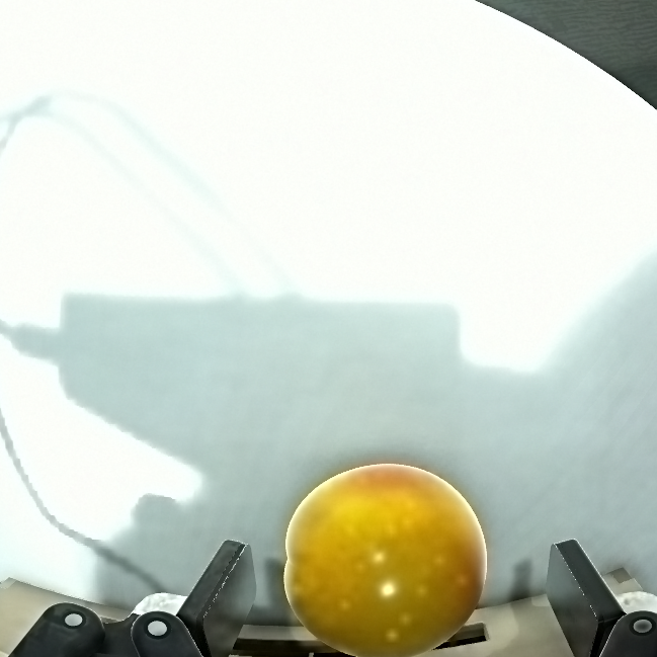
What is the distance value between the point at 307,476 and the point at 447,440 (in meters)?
0.05

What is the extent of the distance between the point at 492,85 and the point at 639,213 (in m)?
0.07

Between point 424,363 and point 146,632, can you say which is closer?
point 146,632

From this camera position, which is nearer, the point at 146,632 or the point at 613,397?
the point at 146,632

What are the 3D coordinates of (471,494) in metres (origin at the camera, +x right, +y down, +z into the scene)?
(0.048, 0.061, 0.150)

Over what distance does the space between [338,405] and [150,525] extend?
0.317ft

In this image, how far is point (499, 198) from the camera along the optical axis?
0.13m

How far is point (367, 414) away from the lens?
0.15 m

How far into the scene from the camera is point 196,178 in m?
0.14

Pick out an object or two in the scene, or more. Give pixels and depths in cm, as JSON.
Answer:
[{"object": "yellow round fruit", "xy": [391, 559], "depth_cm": 10.1}]

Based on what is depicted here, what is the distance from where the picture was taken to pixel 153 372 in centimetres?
15.6

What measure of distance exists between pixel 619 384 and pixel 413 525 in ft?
0.30

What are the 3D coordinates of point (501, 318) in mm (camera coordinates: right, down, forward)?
(55, -2, 140)

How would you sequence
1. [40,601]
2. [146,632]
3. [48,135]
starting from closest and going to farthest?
[146,632], [48,135], [40,601]

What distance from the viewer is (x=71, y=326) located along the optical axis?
6.23 inches

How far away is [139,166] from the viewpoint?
146 millimetres

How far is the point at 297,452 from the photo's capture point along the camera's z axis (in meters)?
0.15

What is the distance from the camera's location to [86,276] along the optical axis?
0.15 meters
